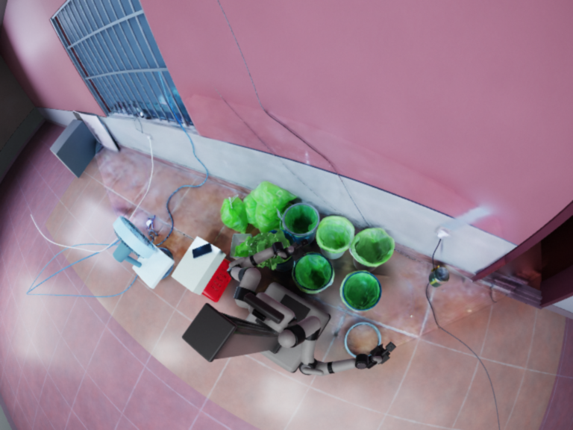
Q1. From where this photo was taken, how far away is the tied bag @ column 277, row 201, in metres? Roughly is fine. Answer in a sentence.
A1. It's about 1.8 m away.

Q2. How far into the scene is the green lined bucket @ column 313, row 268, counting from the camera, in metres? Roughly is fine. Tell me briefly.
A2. Estimated at 1.8 m.

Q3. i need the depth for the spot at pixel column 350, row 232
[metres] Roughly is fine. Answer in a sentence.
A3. It's 1.7 m away.

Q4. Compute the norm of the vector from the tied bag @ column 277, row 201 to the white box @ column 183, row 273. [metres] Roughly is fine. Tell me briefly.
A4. approx 0.8 m

